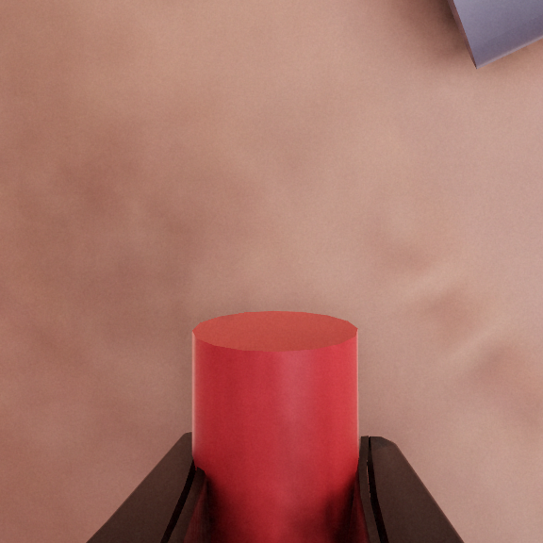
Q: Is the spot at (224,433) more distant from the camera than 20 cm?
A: No
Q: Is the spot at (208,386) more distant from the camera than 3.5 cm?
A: Yes
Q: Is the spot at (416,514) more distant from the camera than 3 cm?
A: Yes
